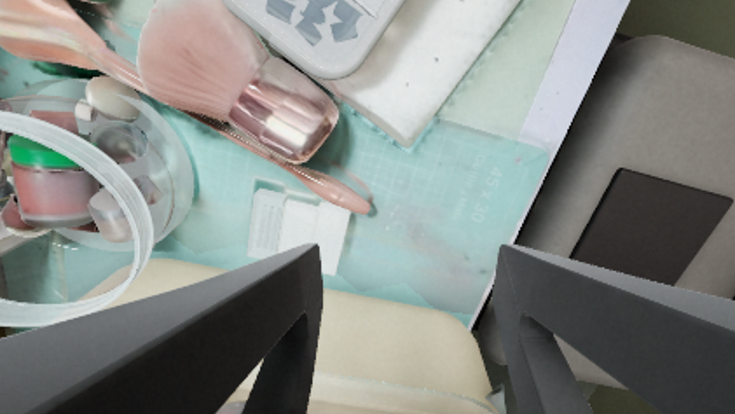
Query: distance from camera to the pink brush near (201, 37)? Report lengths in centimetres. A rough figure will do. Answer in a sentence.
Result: The pink brush near (201, 37) has a depth from the camera of 13 centimetres.
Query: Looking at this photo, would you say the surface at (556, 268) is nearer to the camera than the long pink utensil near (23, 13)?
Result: Yes
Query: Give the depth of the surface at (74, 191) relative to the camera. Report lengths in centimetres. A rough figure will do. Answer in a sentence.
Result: The surface at (74, 191) has a depth from the camera of 16 centimetres.
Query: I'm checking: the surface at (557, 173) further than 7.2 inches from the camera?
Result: Yes
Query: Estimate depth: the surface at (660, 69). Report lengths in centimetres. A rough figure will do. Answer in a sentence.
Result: The range from the camera to the surface at (660, 69) is 34 centimetres.
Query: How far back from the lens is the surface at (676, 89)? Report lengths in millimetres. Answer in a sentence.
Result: The surface at (676, 89) appears at a camera distance of 345 millimetres.
